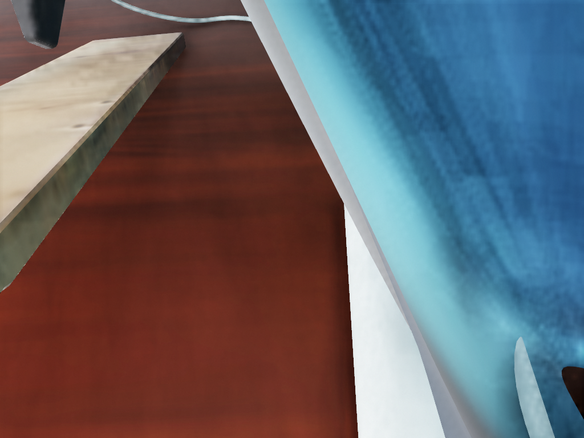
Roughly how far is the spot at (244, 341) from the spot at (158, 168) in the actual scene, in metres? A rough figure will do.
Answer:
about 0.14 meters
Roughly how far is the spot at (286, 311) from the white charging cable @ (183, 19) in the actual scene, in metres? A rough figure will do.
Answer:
about 0.32 meters
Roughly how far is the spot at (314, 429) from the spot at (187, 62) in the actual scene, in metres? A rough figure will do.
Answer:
about 0.31 meters
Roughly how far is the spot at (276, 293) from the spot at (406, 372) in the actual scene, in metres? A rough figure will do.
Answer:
about 0.08 meters
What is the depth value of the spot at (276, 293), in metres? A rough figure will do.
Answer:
about 0.23 meters
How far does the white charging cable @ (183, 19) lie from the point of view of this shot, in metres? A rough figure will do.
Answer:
about 0.43 meters
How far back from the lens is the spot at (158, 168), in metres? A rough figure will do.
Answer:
about 0.30 meters
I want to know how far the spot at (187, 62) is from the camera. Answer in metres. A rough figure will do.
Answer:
about 0.39 meters
